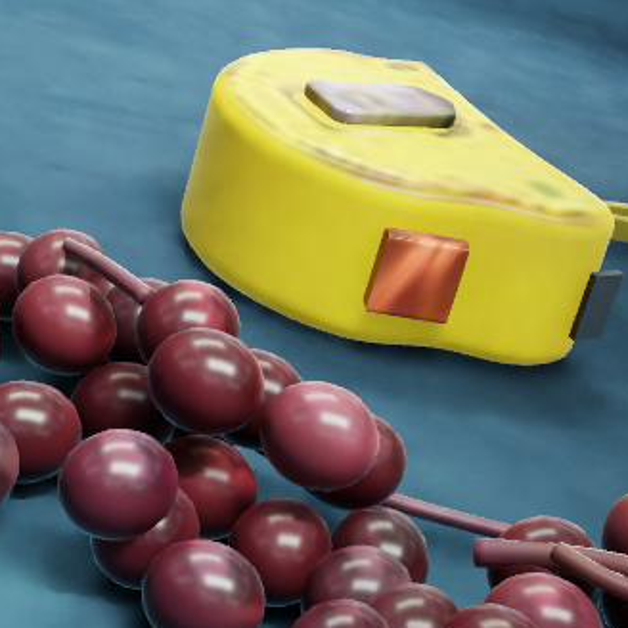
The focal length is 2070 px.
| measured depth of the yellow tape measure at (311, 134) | 380 mm |
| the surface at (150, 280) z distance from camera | 328 mm |
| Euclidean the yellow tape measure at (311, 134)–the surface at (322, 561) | 113 mm |
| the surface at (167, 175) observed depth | 434 mm |
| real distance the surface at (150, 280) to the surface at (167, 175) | 108 mm |
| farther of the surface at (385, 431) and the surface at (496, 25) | The surface at (496, 25) |
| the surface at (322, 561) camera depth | 290 mm |
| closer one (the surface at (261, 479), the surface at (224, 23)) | The surface at (261, 479) |
